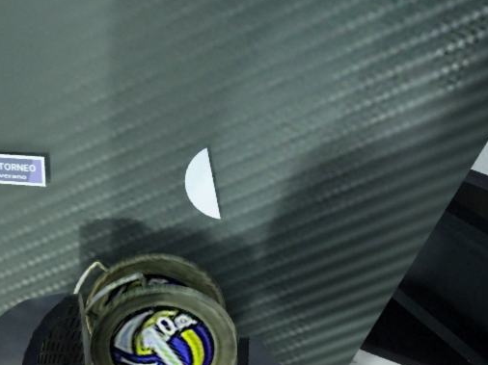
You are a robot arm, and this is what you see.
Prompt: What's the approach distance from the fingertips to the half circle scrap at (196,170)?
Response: 8 millimeters

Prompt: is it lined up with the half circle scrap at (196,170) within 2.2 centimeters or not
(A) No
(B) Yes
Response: A

